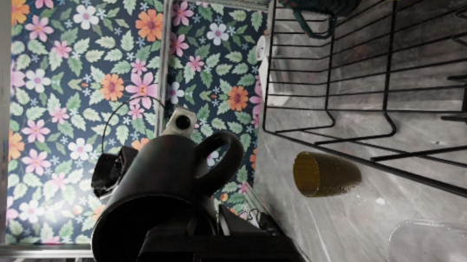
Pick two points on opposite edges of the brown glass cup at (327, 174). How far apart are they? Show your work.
Actual size ≈ 6.6 cm
Edge pixels: (327, 153), (327, 197)
Size in pixels = 197 - 153 = 44 px
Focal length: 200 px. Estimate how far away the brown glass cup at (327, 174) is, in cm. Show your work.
Distance = focal length × actual size / size in pixels = 200 × 6.6 / 44 = 30.0 cm
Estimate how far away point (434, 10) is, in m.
0.232
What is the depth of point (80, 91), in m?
0.757
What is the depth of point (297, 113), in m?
0.497
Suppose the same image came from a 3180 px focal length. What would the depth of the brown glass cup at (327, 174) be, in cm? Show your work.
Distance = focal length × actual size / size in pixels = 3180 × 6.6 / 44 = 477.0 cm
